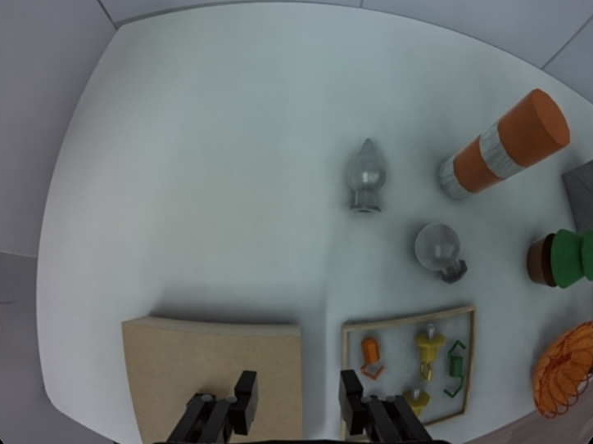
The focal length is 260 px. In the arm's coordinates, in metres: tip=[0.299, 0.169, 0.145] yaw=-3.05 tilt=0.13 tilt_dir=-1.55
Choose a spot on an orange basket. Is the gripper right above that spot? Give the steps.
Orange basket: pixel (550, 352)
Spot straight below the gripper: (296, 354)
Gap right in the image ≈ 0.284 m
Gap up in the image ≈ -0.059 m
Image right, in the arm's axes = (cos(yaw), sin(yaw)) = (cos(-3.05), sin(-3.05)) = (-0.996, -0.091)
Image up, in the arm's axes = (-sin(yaw), cos(yaw)) = (0.091, -0.996)
Move = gap right × image right + gap up × image up = 0.284 × (-0.996, -0.091) + (-0.059) × (0.091, -0.996) = (-0.288, 0.033) m
Target = tip + move = (0.299, 0.169) + (-0.288, 0.033) = (0.011, 0.202) m
Distance to move = √((-0.288)² + 0.033²) = 0.290 m
Lined up (within 0.02 m)? 0.290 ≥ 0.02, so no
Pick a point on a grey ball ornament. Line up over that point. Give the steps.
Grey ball ornament: pixel (432, 250)
Spot straight below the gripper: (296, 354)
Gap right in the image ≈ 0.105 m
Gap up in the image ≈ 0.071 m
Image right, in the arm's axes = (cos(yaw), sin(yaw)) = (cos(-3.05), sin(-3.05)) = (-0.996, -0.091)
Image up, in the arm's axes = (-sin(yaw), cos(yaw)) = (0.091, -0.996)
Move = gap right × image right + gap up × image up = 0.105 × (-0.996, -0.091) + 0.071 × (0.091, -0.996) = (-0.098, -0.080) m
Target = tip + move = (0.299, 0.169) + (-0.098, -0.080) = (0.201, 0.089) m
Distance to move = √((-0.098)² + (-0.080)²) = 0.127 m
Lined up to begin with (within 0.02 m)? 0.127 ≥ 0.02, so no
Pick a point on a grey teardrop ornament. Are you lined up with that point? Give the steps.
Grey teardrop ornament: pixel (371, 181)
Spot straight below the gripper: (296, 354)
Gap right in the image ≈ 0.059 m
Gap up in the image ≈ 0.126 m
Image right, in the arm's axes = (cos(yaw), sin(yaw)) = (cos(-3.05), sin(-3.05)) = (-0.996, -0.091)
Image up, in the arm's axes = (-sin(yaw), cos(yaw)) = (0.091, -0.996)
Move = gap right × image right + gap up × image up = 0.059 × (-0.996, -0.091) + 0.126 × (0.091, -0.996) = (-0.047, -0.131) m
Target = tip + move = (0.299, 0.169) + (-0.047, -0.131) = (0.252, 0.038) m
Distance to move = √((-0.047)² + (-0.131)²) = 0.139 m
Lined up (within 0.02 m)? 0.139 ≥ 0.02, so no
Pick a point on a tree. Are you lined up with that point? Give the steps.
Tree: pixel (554, 252)
Spot straight below the gripper: (296, 354)
Gap right in the image ≈ 0.259 m
Gap up in the image ≈ 0.056 m
Image right, in the arm's axes = (cos(yaw), sin(yaw)) = (cos(-3.05), sin(-3.05)) = (-0.996, -0.091)
Image up, in the arm's axes = (-sin(yaw), cos(yaw)) = (0.091, -0.996)
Move = gap right × image right + gap up × image up = 0.259 × (-0.996, -0.091) + 0.056 × (0.091, -0.996) = (-0.253, -0.079) m
Target = tip + move = (0.299, 0.169) + (-0.253, -0.079) = (0.046, 0.090) m
Distance to move = √((-0.253)² + (-0.079)²) = 0.265 m
Lined up (within 0.02 m)? 0.265 ≥ 0.02, so no
